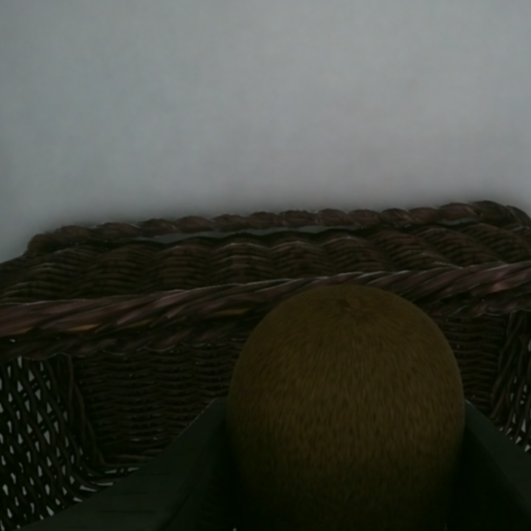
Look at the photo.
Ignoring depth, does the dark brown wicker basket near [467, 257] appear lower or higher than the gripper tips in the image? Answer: The dark brown wicker basket near [467, 257] is higher in the image.
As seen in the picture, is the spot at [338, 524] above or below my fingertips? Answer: The spot at [338, 524] appears below the fingertips in the picture.
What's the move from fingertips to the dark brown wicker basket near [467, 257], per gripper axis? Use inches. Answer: Measured from the fingertips in the gripper frame, the dark brown wicker basket near [467, 257] lies 2 inches to the right, 1 inch up and 3 inches forward.
